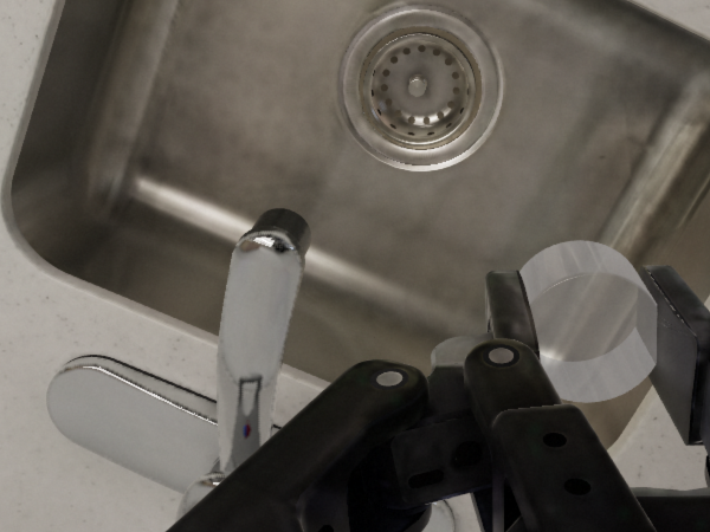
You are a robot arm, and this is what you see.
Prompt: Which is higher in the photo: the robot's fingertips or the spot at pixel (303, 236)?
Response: In the photo, the spot at pixel (303, 236) appears higher than the robot's fingertips.

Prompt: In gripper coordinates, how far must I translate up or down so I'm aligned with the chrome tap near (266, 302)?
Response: The gripper should go 4.2 cm down.

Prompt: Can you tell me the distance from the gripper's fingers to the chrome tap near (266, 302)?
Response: Around 13.2 cm to the chrome tap near (266, 302).

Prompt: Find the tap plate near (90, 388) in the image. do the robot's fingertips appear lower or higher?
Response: The robot's fingertips are higher in the image.

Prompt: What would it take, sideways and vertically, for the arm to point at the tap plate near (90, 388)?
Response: It needs 22.4 cm left and 16.2 cm down.

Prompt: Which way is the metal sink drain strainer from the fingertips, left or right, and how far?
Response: Best guess: 4.1 cm left.

